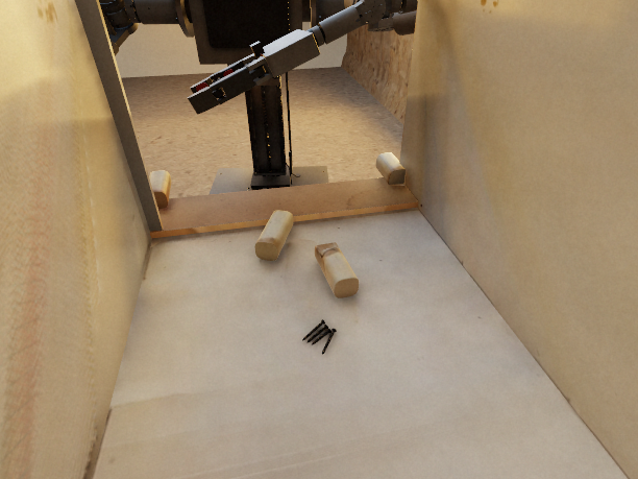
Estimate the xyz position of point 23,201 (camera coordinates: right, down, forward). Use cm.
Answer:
(-29.9, -3.8, 40.3)

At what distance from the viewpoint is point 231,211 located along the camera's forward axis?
92.4 centimetres

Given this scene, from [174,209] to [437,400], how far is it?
696 mm

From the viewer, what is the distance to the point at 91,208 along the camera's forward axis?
1.860 feet

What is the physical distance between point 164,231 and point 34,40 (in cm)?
45.1

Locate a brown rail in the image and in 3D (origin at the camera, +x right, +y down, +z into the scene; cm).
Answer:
[235, 206], at (-19.9, -8.0, 94.2)

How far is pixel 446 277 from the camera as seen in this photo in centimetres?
76.3

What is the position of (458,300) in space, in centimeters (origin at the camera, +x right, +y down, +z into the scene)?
(25.1, 10.9, 71.3)

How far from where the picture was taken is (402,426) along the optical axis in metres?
0.526

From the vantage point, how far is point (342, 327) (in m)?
0.664

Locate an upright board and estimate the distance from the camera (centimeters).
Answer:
(122, 116), 71.3 centimeters

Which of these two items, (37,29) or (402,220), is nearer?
(37,29)

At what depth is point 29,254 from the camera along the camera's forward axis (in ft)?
1.323

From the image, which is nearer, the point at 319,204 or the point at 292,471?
the point at 292,471

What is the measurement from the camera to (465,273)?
0.769 meters

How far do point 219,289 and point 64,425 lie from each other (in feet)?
1.110

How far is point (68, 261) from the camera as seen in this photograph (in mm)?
482

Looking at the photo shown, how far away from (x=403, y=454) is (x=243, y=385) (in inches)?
9.35

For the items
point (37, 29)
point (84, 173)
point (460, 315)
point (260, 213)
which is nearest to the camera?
point (37, 29)
